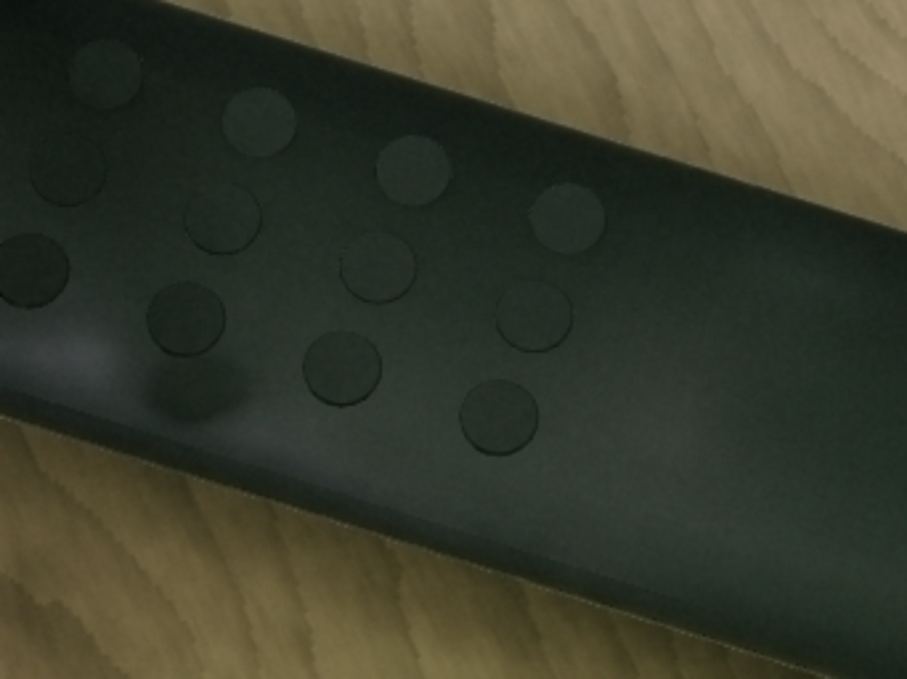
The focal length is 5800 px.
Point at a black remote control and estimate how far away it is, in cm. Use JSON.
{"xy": [335, 316], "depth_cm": 49.5}
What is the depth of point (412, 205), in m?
0.499
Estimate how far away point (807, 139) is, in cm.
53.3
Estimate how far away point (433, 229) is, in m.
0.498
